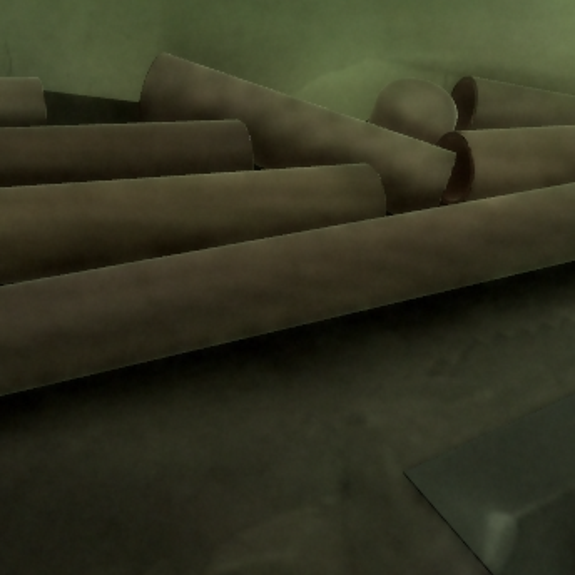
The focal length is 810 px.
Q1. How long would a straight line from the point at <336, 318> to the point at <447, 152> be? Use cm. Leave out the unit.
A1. 7.2

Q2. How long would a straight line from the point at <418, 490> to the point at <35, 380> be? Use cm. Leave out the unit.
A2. 9.9

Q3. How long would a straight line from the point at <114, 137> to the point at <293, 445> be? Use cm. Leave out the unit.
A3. 10.5

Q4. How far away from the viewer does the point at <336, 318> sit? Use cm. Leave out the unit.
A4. 24.3

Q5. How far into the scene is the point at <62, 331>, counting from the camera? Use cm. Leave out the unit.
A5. 18.9

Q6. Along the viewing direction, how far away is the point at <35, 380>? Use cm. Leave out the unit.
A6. 19.1

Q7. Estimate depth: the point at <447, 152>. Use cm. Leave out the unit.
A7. 27.2

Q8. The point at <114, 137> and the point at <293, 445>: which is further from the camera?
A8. point at <114, 137>

